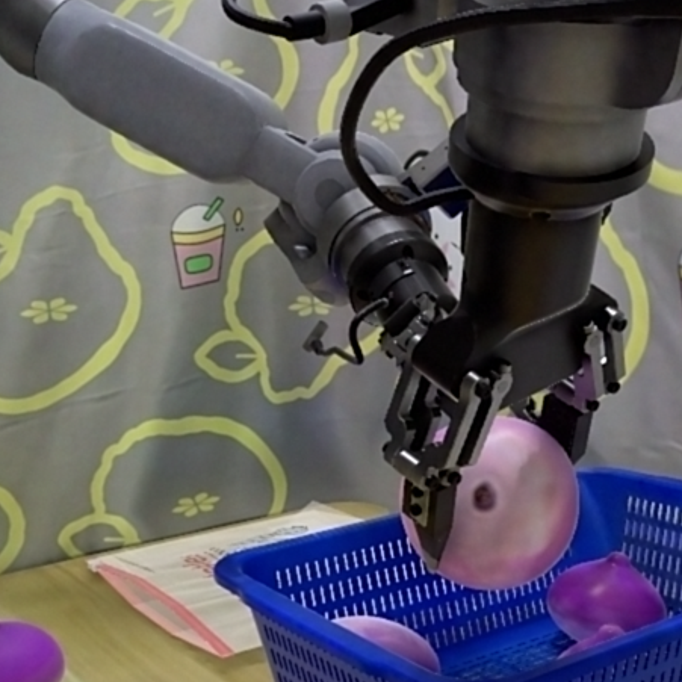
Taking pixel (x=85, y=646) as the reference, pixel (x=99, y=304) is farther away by 20.8 centimetres.
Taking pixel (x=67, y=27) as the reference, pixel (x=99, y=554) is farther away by 24.8 centimetres.
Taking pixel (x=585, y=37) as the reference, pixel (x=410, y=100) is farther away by 69.1 centimetres.
